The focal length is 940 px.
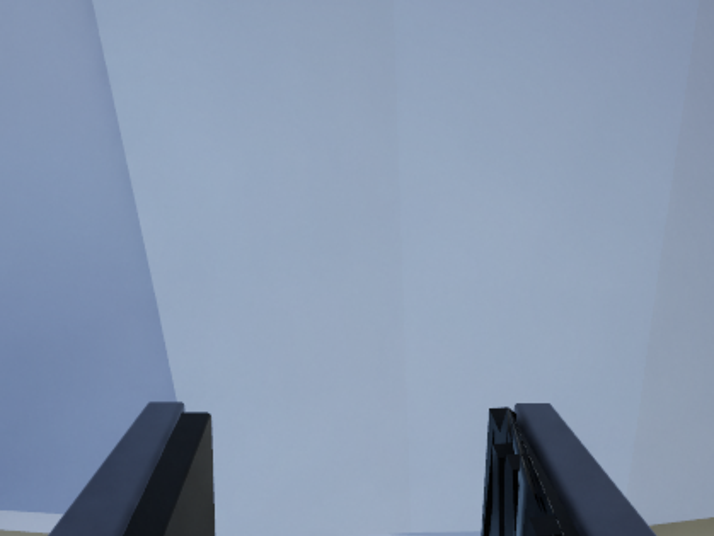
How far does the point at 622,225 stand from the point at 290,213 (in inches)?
2.61

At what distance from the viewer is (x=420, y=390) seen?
0.213m

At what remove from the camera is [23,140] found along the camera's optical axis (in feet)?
0.593

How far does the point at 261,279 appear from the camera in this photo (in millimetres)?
197

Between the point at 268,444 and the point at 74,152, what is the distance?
0.083m

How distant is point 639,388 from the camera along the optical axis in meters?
0.211

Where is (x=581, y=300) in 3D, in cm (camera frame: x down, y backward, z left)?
(0.7, -19.9, -4.7)

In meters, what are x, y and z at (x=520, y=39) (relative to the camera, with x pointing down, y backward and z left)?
(-0.041, -0.169, -0.029)

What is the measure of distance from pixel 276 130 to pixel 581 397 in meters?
0.093

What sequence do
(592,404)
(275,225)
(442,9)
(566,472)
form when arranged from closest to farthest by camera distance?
(566,472) → (442,9) → (275,225) → (592,404)

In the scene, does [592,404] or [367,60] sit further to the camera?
[592,404]

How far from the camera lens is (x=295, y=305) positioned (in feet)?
0.657

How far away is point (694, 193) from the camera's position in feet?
0.608

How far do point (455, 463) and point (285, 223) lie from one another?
0.251 feet

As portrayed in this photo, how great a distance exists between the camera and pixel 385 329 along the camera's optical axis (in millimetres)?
204

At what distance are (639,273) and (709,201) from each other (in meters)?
0.020

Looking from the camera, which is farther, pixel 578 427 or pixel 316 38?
pixel 578 427

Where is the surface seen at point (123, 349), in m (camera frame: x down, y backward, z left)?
(0.018, -0.208, 0.052)

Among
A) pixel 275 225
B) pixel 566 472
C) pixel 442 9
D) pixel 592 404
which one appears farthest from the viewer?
pixel 592 404

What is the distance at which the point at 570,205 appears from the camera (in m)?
0.187

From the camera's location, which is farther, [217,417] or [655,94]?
[217,417]

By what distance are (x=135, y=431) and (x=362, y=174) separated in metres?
0.102

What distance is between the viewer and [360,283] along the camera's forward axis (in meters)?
0.198
